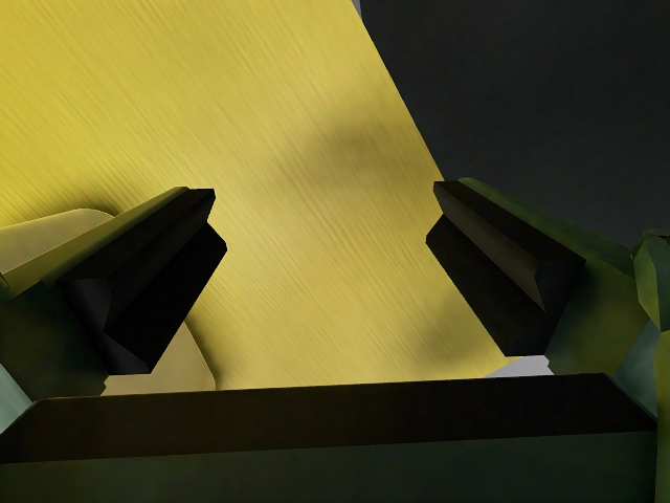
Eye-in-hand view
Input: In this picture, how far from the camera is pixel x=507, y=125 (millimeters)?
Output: Pixel x=507, y=125 is at a depth of 423 millimeters.
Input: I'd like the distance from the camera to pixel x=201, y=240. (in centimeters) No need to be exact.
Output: The z-distance from the camera to pixel x=201, y=240 is 8 centimeters.
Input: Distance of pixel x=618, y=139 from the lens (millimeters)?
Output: The camera is separated from pixel x=618, y=139 by 282 millimeters.
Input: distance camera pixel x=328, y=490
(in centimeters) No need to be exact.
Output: The distance between the lens and pixel x=328, y=490 is 2 centimeters.
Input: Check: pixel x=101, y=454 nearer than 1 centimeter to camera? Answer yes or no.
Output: No
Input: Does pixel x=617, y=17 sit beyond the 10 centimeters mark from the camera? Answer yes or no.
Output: Yes
